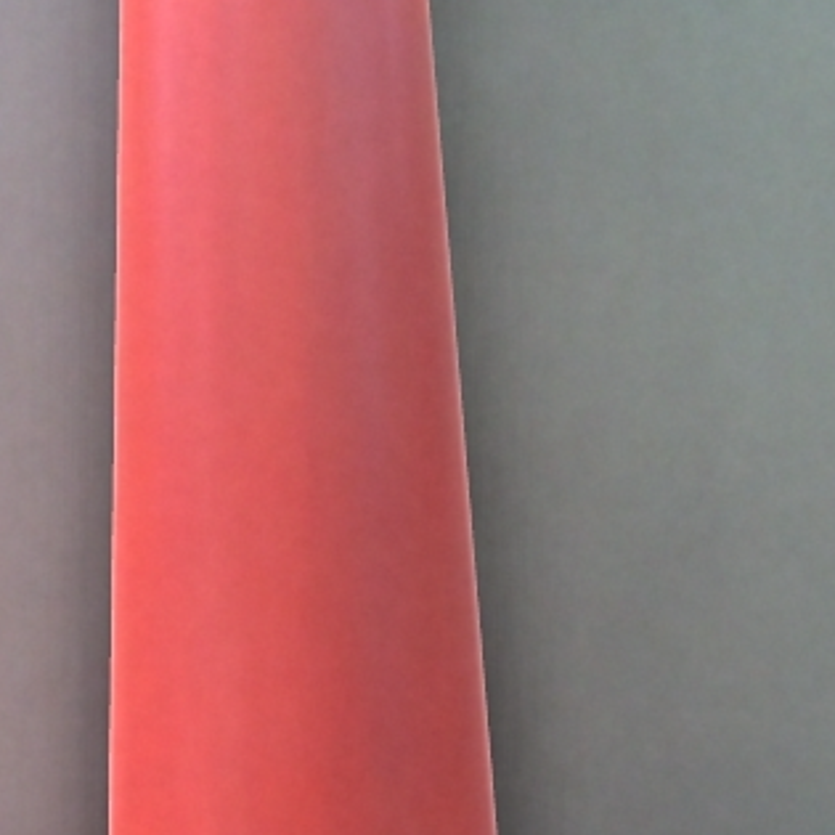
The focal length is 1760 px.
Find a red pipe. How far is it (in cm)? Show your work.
Pixel: (239, 785)
Endpoints: (111, 670), (482, 670)
Apparent size = 482 - 111 = 371 px
Real size: about 1.9 cm
Distance = focal length * real size / apparent size = 1760 * 1.9 / 371 = 9.0 cm
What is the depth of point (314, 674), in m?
0.09
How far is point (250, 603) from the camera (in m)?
0.09
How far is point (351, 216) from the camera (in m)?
0.10
